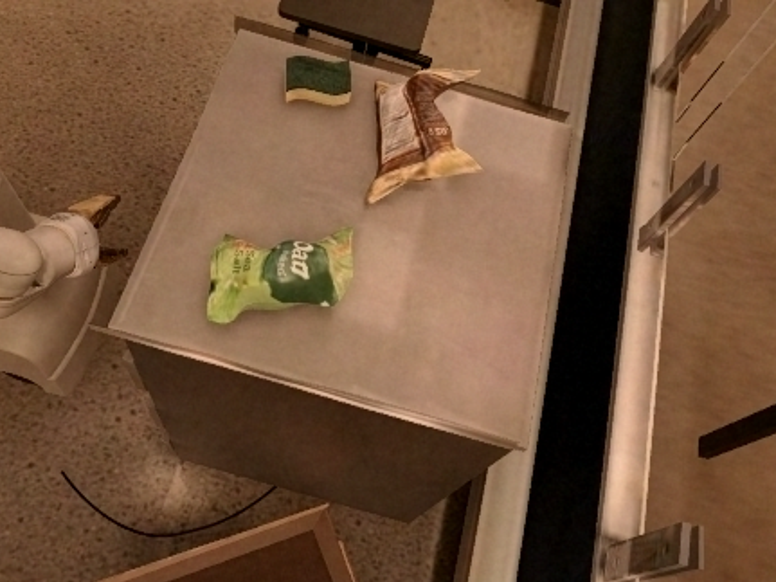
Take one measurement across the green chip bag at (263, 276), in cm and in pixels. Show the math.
Physical span: about 20.1 cm
Opposite edges: (211, 280), (352, 271)
Apparent span = sqrt((352 - 211)^2 + (280 - 271)^2) = 141 px
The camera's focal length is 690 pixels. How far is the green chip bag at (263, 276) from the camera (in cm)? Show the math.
Distance from the camera = focal length * physical span / apparent span = 690 * 20.1 / 141 = 98.4 cm
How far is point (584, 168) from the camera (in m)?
1.696
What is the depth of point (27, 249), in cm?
88.7
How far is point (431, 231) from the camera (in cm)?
110.8
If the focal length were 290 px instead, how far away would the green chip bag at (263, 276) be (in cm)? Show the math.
Distance from the camera = focal length * physical span / apparent span = 290 * 20.1 / 141 = 41.3 cm
